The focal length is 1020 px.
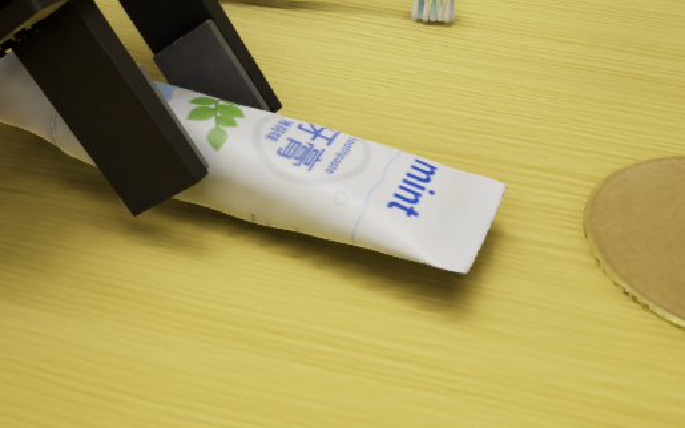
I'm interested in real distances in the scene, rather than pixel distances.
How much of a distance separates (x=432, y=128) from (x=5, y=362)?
17.8 cm

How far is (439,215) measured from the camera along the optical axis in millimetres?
295

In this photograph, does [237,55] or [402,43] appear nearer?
[237,55]

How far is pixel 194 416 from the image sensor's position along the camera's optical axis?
0.837ft

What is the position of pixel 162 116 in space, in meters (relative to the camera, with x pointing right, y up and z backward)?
(-0.051, 0.028, -0.288)

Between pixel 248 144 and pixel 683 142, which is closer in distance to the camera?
pixel 248 144

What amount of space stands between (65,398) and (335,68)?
0.642 feet

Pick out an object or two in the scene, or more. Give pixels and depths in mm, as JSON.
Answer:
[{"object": "white toothpaste tube", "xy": [331, 185], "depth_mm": 295}]

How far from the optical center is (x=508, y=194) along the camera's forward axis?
342 mm

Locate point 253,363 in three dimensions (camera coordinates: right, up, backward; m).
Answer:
(-0.024, -0.040, -0.271)

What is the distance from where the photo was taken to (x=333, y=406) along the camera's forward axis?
26.1 centimetres

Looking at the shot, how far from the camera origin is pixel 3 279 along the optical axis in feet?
0.959

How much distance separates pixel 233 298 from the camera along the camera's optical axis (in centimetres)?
29.2

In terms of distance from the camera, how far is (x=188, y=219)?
321mm

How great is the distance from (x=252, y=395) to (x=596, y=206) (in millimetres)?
138

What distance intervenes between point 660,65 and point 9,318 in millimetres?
282

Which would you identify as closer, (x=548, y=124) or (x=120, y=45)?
(x=120, y=45)

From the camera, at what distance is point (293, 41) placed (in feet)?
1.392
